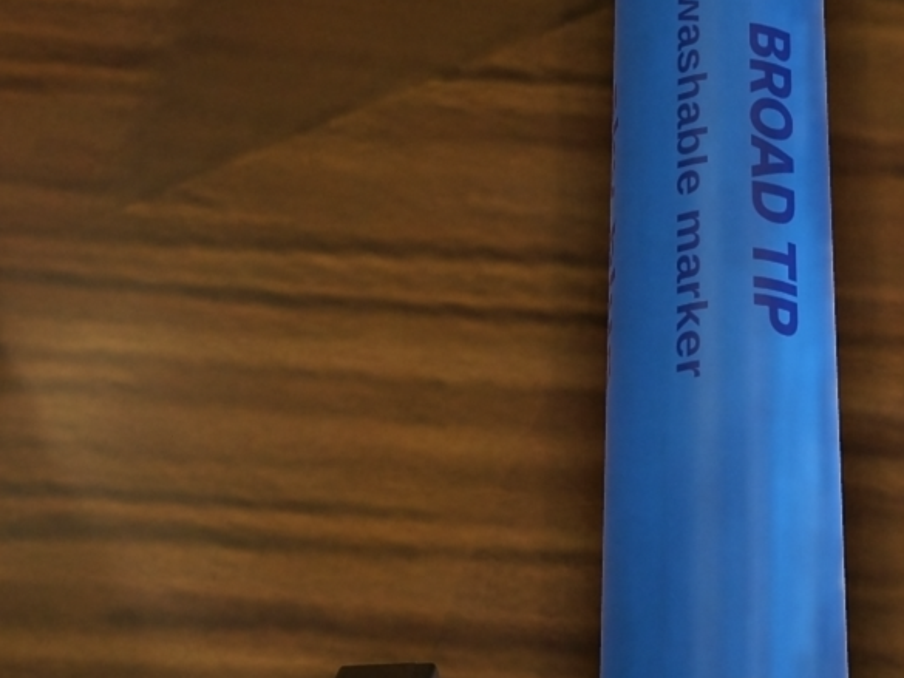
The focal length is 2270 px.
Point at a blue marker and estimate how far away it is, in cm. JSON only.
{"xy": [736, 110], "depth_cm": 18.1}
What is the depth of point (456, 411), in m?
0.189
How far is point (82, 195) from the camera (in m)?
0.200
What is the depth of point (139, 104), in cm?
20.5
